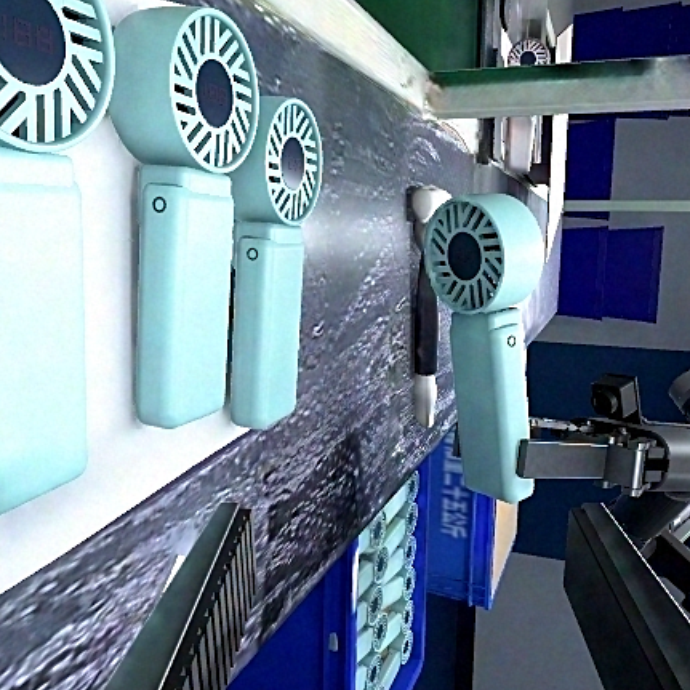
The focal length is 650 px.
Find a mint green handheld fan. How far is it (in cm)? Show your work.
Pixel: (481, 357)
Edge pixels: (484, 193), (484, 494)
Size in pixels = 494 − 193 = 301 px
True size ≈ 17.4 cm
Distance = focal length × true size ÷ size in pixels = 650 × 17.4 ÷ 301 = 37.6 cm
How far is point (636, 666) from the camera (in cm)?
10.2
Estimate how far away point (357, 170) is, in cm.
52.2
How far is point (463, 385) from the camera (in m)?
0.379
